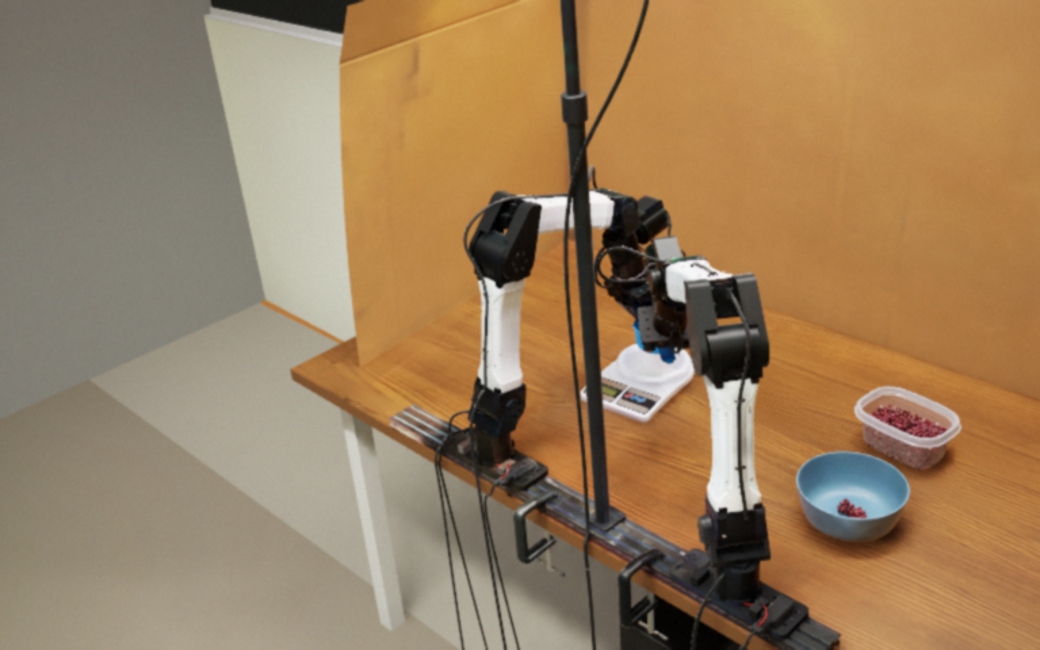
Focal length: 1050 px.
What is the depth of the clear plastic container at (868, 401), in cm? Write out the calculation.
Real size ≈ 12.2 cm
Opposite edges: (888, 456), (919, 395)
Size in pixels = √((919 - 888)² + (456 - 395)²) = 68 px
Distance from the camera = focal length × real size / size in pixels = 1050 × 12.2 / 68 = 188.4 cm
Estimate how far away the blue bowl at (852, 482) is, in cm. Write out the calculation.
Real size ≈ 16.7 cm
Opposite edges: (798, 496), (908, 496)
Size in pixels = 908 - 798 = 110 px
Distance from the camera = focal length × real size / size in pixels = 1050 × 16.7 / 110 = 159.4 cm
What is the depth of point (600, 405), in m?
1.534
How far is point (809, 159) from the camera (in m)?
2.043
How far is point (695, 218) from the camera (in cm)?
231.5
